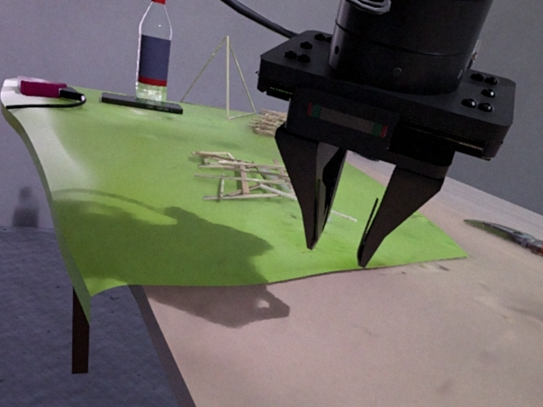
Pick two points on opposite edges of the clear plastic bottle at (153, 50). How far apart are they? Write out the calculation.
Actual size ≈ 6.8 cm
Opposite edges: (138, 49), (170, 52)
Size in the image = √((170 - 138)² + (52 - 49)²) = 32 px
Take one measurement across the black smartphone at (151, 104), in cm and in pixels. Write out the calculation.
Actual size ≈ 16.1 cm
Opposite edges: (101, 97), (183, 109)
Size in the image = √((183 - 101)² + (109 - 97)²) = 83 px
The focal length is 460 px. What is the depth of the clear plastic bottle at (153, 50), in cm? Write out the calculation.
Depth = focal length × actual size / size in the image = 460 × 6.8 / 32 = 97.8 cm
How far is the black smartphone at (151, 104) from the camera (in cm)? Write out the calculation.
Depth = focal length × actual size / size in the image = 460 × 16.1 / 83 = 89.2 cm
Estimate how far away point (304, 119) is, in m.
0.192
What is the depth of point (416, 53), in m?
0.168
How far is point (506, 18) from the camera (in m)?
1.415
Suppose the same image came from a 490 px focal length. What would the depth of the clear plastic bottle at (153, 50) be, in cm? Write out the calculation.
Depth = focal length × actual size / size in the image = 490 × 6.8 / 32 = 104.1 cm
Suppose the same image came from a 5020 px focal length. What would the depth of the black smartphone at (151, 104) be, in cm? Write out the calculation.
Depth = focal length × actual size / size in the image = 5020 × 16.1 / 83 = 973.8 cm
